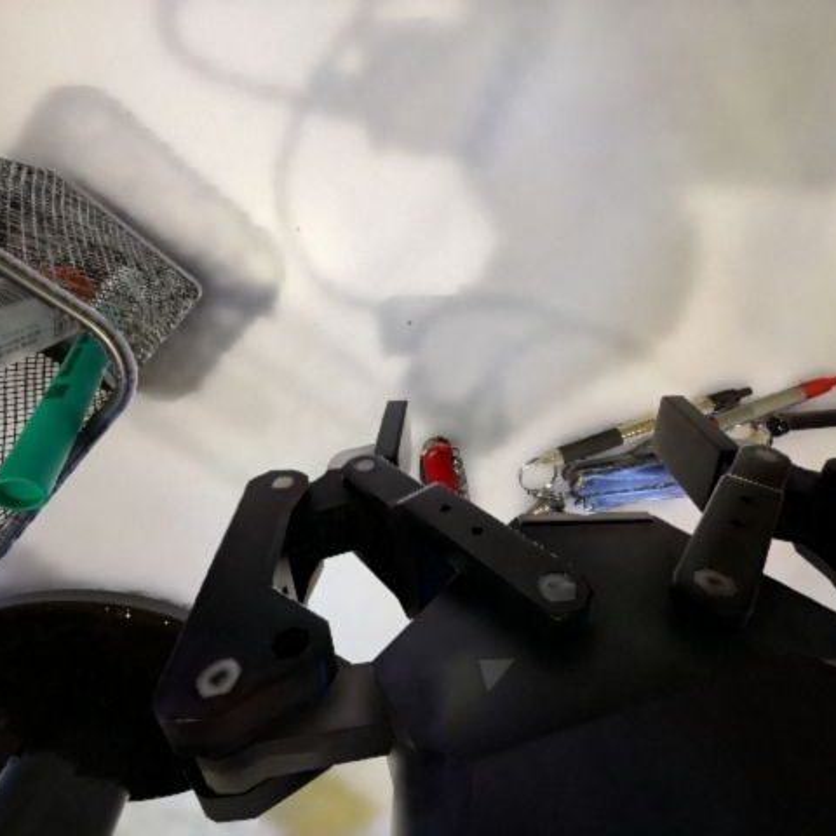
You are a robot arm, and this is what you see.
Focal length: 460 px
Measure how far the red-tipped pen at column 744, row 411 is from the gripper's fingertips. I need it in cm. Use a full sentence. The straight-line distance between the gripper tips and the red-tipped pen at column 744, row 411 is 19 centimetres.
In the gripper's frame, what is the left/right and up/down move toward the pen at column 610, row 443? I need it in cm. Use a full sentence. The alignment correction needed for the pen at column 610, row 443 in the gripper frame is 7 centimetres right and 7 centimetres down.
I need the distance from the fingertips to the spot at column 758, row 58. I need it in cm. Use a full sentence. The distance from the fingertips to the spot at column 758, row 58 is 20 centimetres.
